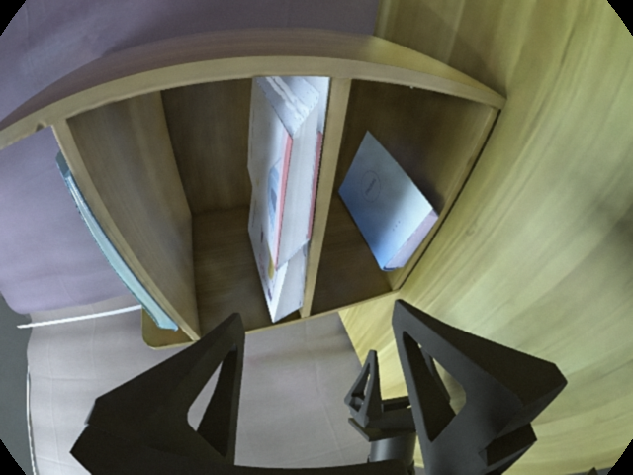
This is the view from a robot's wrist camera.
Which is closer: the blue album at column 378, row 207, pixel column 362, row 332?
Answer:
The blue album at column 378, row 207
Give the 3D distance separating the blue album at column 378, row 207 and pixel column 286, row 82. Report lengths in centimetres.
Answer:
20.6cm
Depth to pixel column 104, row 135, please. Report lengths in centimetres.
Answer:
12.3cm
